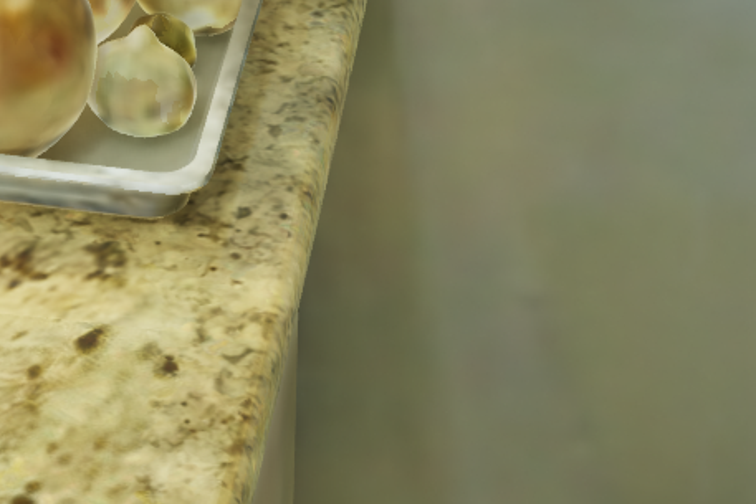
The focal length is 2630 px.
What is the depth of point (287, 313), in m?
1.075
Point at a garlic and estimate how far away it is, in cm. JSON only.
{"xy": [121, 90], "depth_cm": 114.4}
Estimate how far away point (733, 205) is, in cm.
140.6
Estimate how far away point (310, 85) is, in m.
1.204
